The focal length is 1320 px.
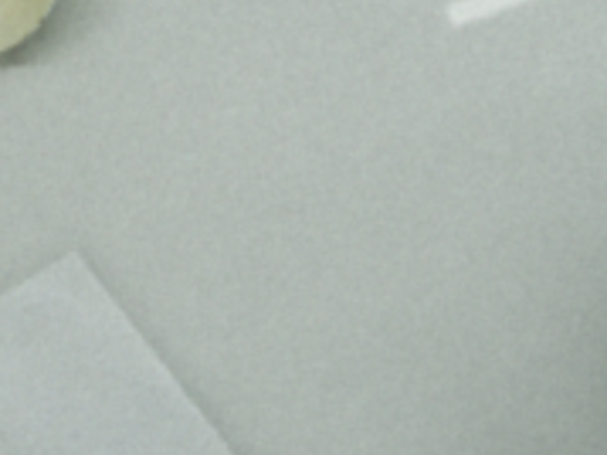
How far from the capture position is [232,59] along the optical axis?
0.291 meters

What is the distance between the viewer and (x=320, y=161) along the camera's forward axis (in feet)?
0.974

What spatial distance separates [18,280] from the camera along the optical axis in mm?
304

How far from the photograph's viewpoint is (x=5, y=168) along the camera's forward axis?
11.69 inches

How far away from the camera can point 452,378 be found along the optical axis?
0.310m

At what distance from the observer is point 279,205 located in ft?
0.982

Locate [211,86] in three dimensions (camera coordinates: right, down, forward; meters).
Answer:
(-0.020, -0.031, 0.292)

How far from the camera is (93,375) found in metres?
0.308

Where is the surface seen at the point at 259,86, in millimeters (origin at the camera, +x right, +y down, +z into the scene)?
(-10, -31, 292)

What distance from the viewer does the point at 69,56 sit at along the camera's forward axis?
29.0 centimetres

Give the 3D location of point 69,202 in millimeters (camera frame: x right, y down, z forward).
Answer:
(-53, -6, 299)

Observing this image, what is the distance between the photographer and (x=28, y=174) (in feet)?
0.976
